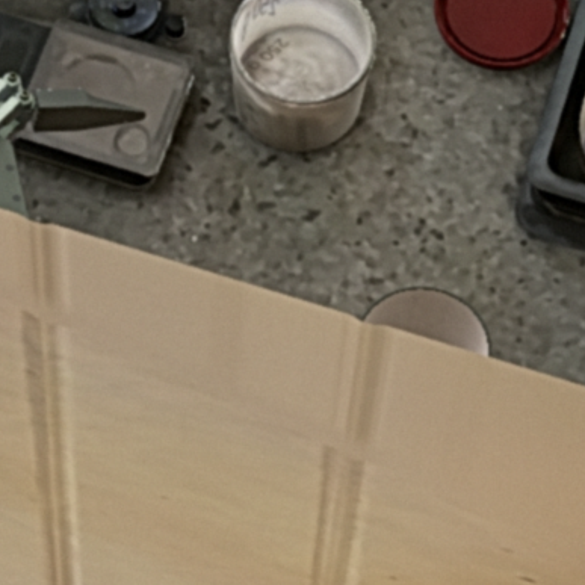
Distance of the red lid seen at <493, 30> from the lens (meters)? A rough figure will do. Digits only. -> 2.0
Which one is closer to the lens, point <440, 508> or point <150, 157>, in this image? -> point <440, 508>
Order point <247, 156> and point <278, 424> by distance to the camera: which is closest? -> point <278, 424>
